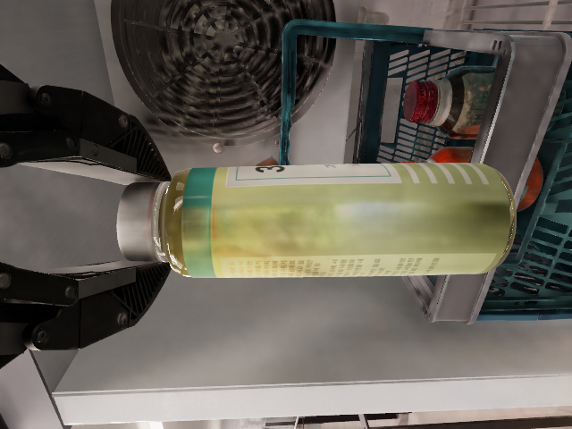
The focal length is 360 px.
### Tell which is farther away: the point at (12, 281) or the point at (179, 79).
the point at (179, 79)

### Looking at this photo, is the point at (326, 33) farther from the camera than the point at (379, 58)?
no

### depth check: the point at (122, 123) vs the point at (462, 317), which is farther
the point at (462, 317)

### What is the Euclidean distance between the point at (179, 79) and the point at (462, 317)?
about 0.313 m

